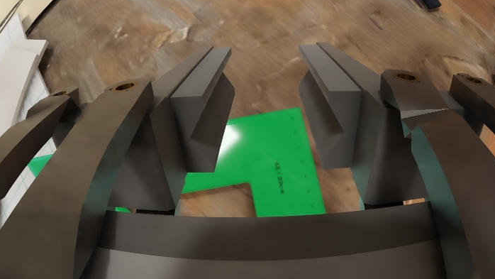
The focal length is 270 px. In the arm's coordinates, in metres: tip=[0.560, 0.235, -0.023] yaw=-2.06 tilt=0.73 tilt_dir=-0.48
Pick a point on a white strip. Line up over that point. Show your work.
White strip: at (30, 46)
Spot straight below the gripper: (268, 117)
Offset right in the picture ≈ -0.254 m
Offset up in the picture ≈ 0.088 m
Picture right, in the arm's axes = (cos(yaw), sin(yaw)) = (cos(-2.06), sin(-2.06)) = (-0.470, -0.883)
Picture up, in the arm's axes = (-sin(yaw), cos(yaw)) = (0.883, -0.470)
Move = offset right × picture right + offset up × picture up = -0.254 × (-0.470, -0.883) + 0.088 × (0.883, -0.470) = (0.197, 0.183) m
Goal = tip + move = (0.560, 0.235) + (0.197, 0.183) = (0.757, 0.418) m
Length of the move = √(0.197² + 0.183²) = 0.269 m
Lined up to begin with (within 0.02 m)? 0.269 ≥ 0.02, so no
